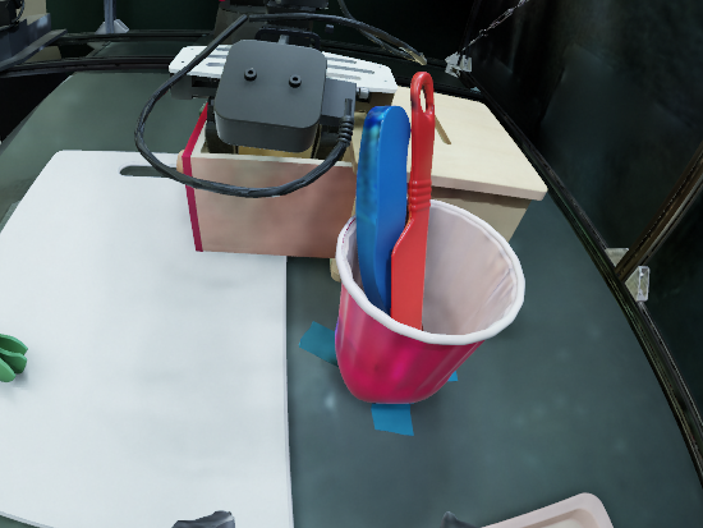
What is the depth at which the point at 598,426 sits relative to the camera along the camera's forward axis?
262 millimetres

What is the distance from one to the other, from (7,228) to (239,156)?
0.818ft

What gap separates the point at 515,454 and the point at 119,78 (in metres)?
0.691

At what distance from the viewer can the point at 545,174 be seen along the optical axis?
0.496 meters

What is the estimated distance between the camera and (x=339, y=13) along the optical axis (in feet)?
2.263

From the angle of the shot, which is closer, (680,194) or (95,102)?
(680,194)

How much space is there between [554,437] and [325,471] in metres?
0.168

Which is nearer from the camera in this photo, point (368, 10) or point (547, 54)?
point (547, 54)

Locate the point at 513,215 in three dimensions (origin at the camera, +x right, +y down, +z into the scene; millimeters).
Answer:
(126, -37, 294)

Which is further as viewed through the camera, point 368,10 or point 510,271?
point 368,10

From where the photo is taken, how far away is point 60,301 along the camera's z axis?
0.245 m

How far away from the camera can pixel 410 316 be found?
9.03 inches

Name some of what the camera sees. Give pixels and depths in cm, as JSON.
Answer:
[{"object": "red cup", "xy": [473, 288], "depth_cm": 23.6}, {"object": "red toy knife", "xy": [409, 299], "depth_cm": 22.4}]

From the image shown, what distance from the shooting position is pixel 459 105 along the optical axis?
348mm

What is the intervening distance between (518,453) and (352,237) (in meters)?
0.190

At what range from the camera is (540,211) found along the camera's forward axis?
45.4 centimetres

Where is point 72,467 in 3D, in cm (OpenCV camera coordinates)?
(-16.3, 12.1, 17.5)

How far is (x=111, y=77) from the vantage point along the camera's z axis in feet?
1.676
